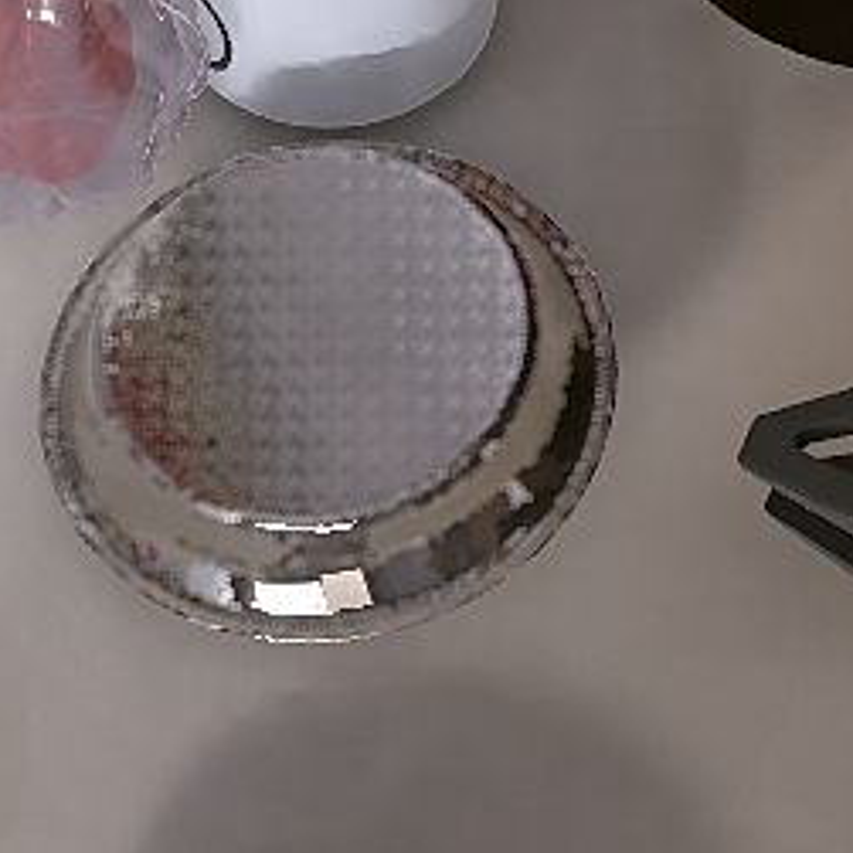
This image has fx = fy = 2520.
### Quick one: is the silver steel plate at (x=321, y=412) under 0.075 m wide?
No.

